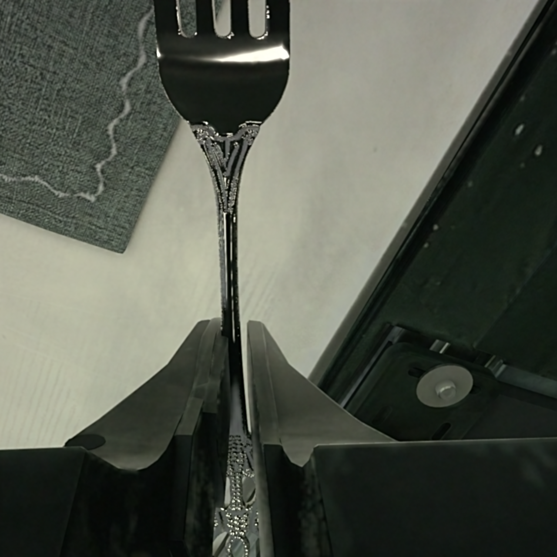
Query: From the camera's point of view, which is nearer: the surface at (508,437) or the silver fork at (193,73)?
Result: Looking at the surface at (508,437) and the silver fork at (193,73), what sits nearer the lens is the silver fork at (193,73).
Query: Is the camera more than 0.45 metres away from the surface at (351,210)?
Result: No.
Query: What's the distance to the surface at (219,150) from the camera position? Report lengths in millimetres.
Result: Along the camera's viewing axis, the surface at (219,150) is 110 millimetres out.
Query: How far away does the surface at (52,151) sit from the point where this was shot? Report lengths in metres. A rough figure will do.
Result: In this image, the depth of the surface at (52,151) is roughly 0.22 metres.
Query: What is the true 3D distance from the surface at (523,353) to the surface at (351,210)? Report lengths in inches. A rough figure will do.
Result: The surface at (351,210) lies at a distance from the surface at (523,353) of about 5 inches.
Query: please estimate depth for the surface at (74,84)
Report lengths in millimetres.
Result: In camera coordinates, the surface at (74,84) has a depth of 206 millimetres.
